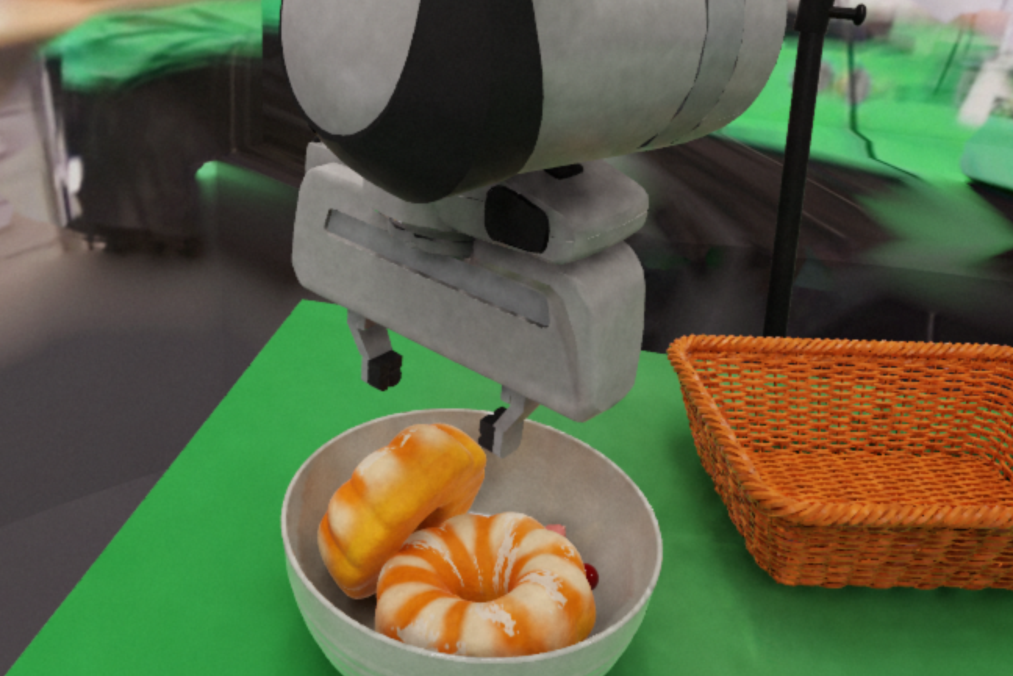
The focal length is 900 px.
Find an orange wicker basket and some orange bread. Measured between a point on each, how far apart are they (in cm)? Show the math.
Orange wicker basket: pixel (879, 543), depth ≈ 53.5 cm
Orange bread: pixel (408, 473), depth ≈ 46.8 cm
Offset across the image ≈ 28.5 cm
Depth offset = 53.5 − 46.8 = 6.7 cm
Total distance = √(offset across the image² + depth offset²) = √(28.5² + 6.7²) = 29.3 cm
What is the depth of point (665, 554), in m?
0.599
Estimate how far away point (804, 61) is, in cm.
93.3
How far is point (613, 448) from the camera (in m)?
0.708
